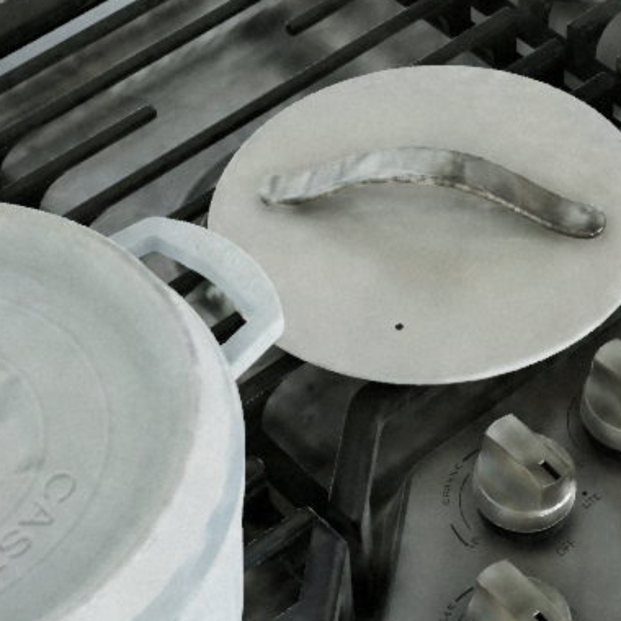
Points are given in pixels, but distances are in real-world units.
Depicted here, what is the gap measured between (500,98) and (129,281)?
288 millimetres

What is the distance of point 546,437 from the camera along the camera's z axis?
0.88 m

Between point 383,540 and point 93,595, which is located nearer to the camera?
point 93,595

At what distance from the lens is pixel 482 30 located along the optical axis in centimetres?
102.1

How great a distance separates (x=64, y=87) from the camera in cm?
110.3

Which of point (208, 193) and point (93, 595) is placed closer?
point (93, 595)

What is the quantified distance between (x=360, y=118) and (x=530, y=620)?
287 millimetres

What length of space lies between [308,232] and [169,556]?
0.923ft

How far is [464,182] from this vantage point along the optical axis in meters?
0.89

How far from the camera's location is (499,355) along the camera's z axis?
857 millimetres

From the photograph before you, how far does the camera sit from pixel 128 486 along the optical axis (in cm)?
68.9

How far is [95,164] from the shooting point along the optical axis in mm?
1069

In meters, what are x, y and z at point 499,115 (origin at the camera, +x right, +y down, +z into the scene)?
(0.089, -0.092, 0.958)

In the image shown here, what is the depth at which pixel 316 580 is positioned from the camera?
0.80 m

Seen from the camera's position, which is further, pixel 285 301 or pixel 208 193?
pixel 208 193

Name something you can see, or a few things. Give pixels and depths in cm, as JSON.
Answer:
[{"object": "white lid", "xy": [407, 272], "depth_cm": 89.4}]

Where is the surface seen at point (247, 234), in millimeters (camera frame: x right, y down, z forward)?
(-28, -34, 919)

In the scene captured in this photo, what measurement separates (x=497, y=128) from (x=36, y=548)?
0.37m
